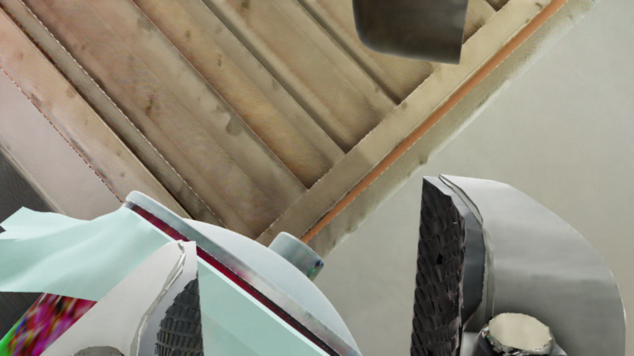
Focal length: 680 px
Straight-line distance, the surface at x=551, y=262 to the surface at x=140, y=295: 2.4 in.
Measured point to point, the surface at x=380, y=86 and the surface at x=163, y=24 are 7.4 in apart.
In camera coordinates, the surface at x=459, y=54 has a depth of 11.7 in.
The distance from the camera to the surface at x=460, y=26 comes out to 11.0 in.
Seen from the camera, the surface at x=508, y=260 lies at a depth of 3.4 in.
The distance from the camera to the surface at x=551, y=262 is 3.3 in.
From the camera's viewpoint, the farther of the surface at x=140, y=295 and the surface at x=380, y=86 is the surface at x=380, y=86.
